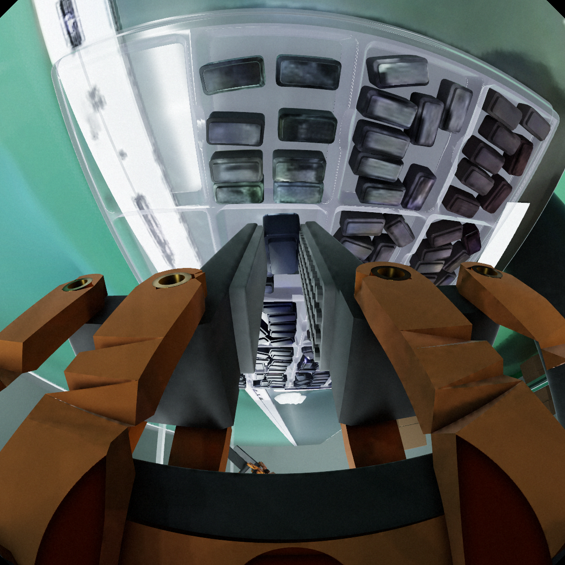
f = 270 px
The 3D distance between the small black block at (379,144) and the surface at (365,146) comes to 0.7cm.
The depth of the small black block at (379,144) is 11.4cm.
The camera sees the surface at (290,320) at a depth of 24.7cm.
